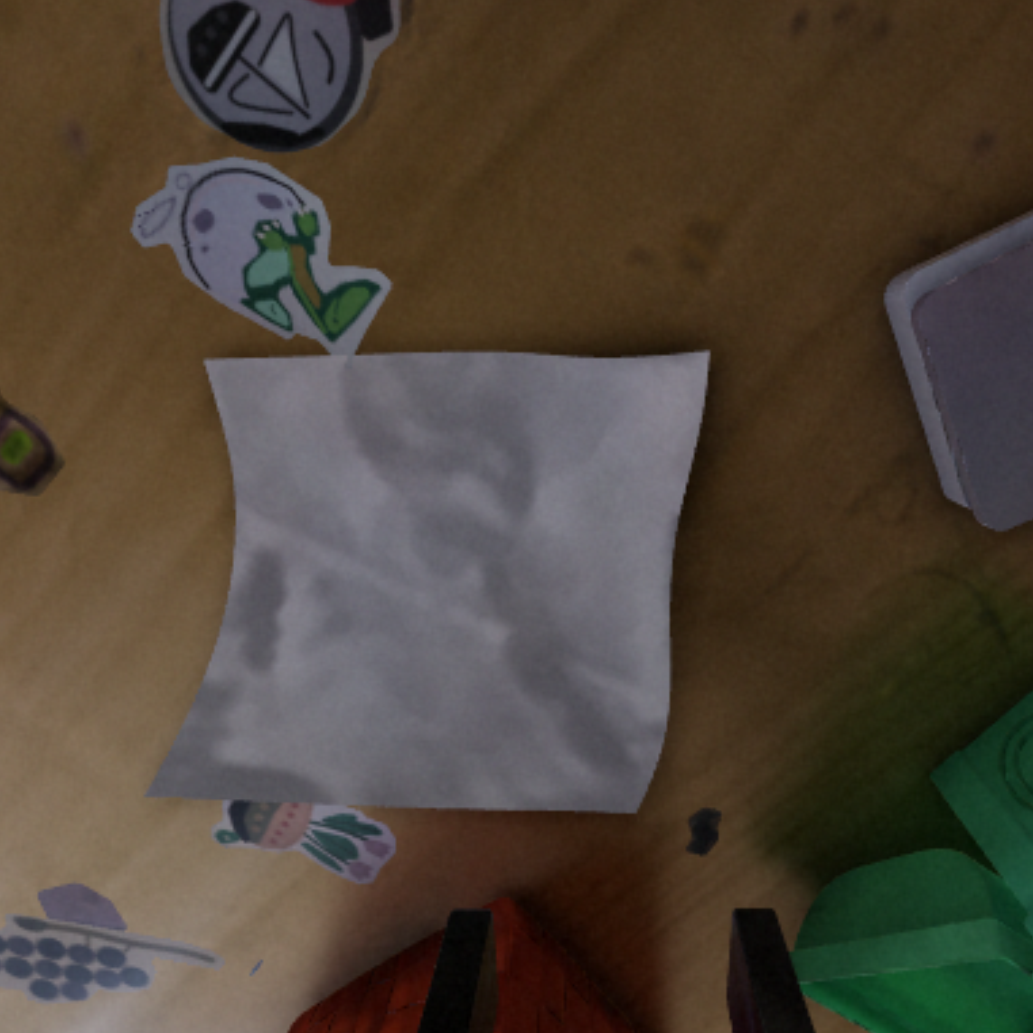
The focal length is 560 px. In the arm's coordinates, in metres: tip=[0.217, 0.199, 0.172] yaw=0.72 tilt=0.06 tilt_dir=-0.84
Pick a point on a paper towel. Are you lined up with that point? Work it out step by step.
Paper towel: pixel (527, 557)
Spot straight below the gripper: (608, 675)
Offset right in the image: about -0.025 m
Offset up in the image: about 0.041 m
Image right, in the arm's axes = (cos(yaw), sin(yaw)) = (cos(0.72), sin(0.72)) = (0.752, 0.659)
Image up, in the arm's axes = (-sin(yaw), cos(yaw)) = (-0.659, 0.752)
Move = offset right * image right + offset up * image up = -0.025 * (0.752, 0.659) + 0.041 * (-0.659, 0.752) = (-0.046, 0.014) m
New position = tip + move = (0.217, 0.199) + (-0.046, 0.014) = (0.171, 0.213) m
Length of the move = sqrt((-0.046)^2 + 0.014^2) = 0.048 m
Lined up (within 0.02 m)? 0.048 >= 0.02, so no
